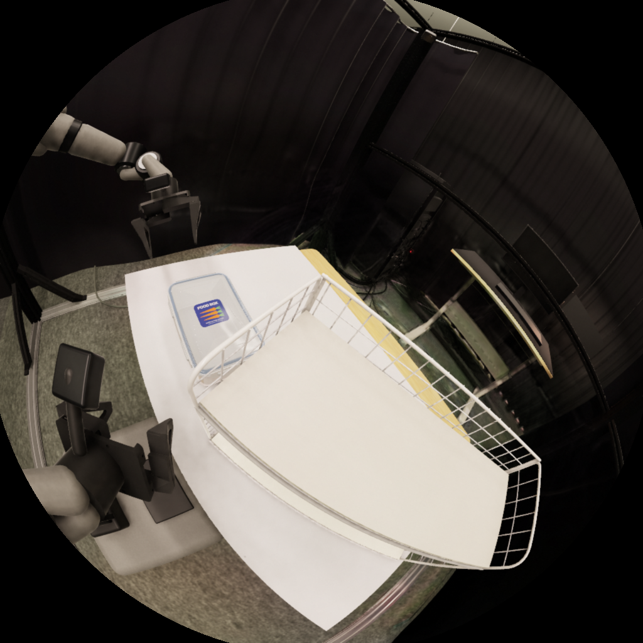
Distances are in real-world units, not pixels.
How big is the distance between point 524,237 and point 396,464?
5.389ft

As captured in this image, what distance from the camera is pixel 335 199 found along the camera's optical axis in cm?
137.3

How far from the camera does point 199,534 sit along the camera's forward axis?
405 millimetres

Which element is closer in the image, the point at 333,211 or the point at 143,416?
the point at 143,416

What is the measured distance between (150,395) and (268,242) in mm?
1594

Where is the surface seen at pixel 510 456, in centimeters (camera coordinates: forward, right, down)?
(93.5, 121.0, 86.5)

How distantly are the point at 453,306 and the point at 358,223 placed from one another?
0.968m

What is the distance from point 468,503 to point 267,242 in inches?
72.01

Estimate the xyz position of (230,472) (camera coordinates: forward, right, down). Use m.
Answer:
(0.271, -0.135, 0.223)

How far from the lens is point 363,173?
142.5cm

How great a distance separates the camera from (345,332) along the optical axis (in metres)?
0.541

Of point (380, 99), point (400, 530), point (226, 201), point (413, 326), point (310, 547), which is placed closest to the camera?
point (400, 530)

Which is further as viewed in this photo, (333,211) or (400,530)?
(333,211)

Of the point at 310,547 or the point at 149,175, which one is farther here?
the point at 149,175

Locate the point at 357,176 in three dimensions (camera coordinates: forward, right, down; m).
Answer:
(1.257, 0.230, -0.927)

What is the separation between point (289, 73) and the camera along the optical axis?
2.380ft

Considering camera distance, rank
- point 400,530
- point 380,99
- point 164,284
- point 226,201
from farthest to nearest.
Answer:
point 226,201, point 380,99, point 164,284, point 400,530

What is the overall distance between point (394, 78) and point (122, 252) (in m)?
1.924

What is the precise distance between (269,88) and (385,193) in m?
1.029

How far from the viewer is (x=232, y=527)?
0.709 ft

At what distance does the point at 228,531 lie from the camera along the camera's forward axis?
8.24 inches

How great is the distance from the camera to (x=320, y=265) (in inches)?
28.09

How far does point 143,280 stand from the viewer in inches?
15.81
